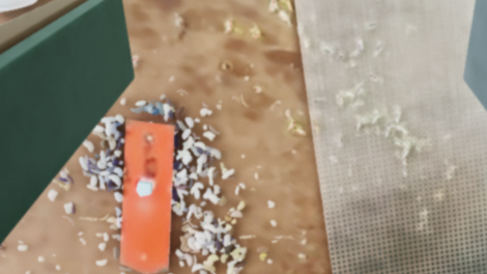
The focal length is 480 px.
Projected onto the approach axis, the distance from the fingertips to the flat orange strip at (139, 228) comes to 15.9 centimetres.
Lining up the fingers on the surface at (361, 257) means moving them 4.6 centimetres to the right and 23.2 centimetres down.
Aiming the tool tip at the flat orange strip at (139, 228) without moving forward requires 11.3 centimetres to the left and 19.9 centimetres down.
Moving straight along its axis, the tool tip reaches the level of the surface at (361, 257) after 16.9 centimetres.
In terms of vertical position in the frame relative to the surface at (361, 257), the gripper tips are further up.
